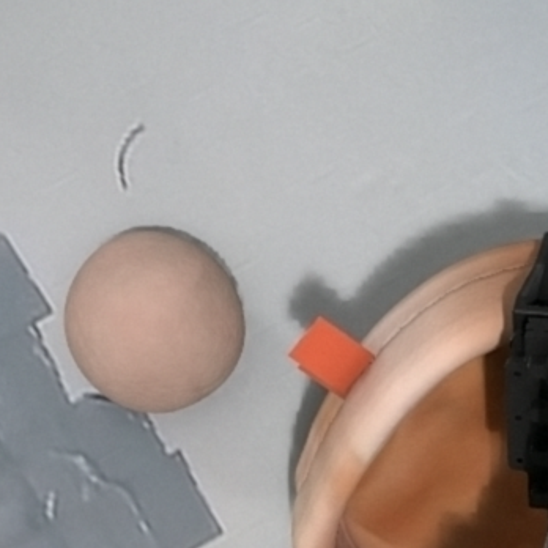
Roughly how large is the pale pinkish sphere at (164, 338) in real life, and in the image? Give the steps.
Real span ≈ 8.7 cm
Edge pixels: (102, 245), (204, 398)
Apparent span = √((204 - 102)² + (398 - 245)²) = 184 px
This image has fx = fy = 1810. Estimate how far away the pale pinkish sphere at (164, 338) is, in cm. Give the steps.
Depth = focal length · real span / apparent span = 1810 · 8.7 / 184 = 85.6 cm
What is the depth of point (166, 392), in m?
0.847
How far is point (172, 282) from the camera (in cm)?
83.7
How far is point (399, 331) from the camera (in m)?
0.695
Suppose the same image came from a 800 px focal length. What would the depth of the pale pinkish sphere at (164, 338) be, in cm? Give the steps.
Depth = focal length · real span / apparent span = 800 · 8.7 / 184 = 37.8 cm
